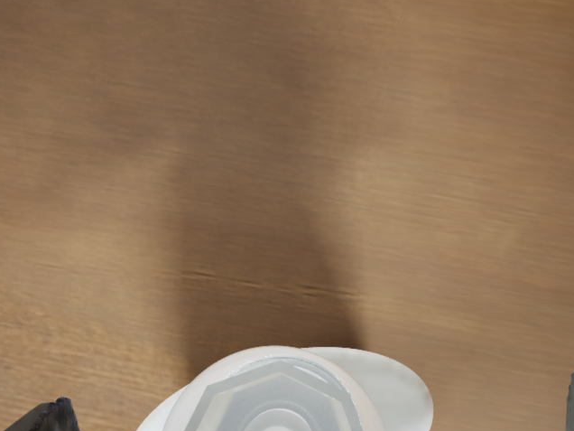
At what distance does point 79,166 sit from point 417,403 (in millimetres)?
162

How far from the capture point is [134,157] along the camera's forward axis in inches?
9.78

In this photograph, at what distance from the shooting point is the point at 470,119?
0.823 feet

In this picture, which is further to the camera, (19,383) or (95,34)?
(95,34)

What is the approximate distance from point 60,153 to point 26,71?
3.5 centimetres

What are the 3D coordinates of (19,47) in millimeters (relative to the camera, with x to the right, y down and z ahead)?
(-100, -63, 259)

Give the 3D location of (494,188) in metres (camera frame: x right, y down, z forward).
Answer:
(0.075, -0.010, 0.244)

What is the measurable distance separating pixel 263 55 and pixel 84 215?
0.088 meters

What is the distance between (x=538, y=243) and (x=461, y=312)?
3.8cm

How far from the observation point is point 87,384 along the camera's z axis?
0.229 metres

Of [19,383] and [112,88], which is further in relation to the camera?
[112,88]

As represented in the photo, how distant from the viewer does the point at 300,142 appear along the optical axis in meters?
0.249

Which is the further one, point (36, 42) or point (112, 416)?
point (36, 42)

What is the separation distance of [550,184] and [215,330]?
0.131 meters

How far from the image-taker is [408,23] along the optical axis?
261 mm

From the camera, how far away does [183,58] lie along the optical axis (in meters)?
0.258

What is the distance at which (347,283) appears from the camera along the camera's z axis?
237 millimetres

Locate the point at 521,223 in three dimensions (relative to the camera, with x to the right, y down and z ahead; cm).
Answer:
(8.4, 0.3, 24.1)

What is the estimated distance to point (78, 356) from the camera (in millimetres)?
232

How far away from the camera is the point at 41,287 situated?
9.34 inches

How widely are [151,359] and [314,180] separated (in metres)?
0.084
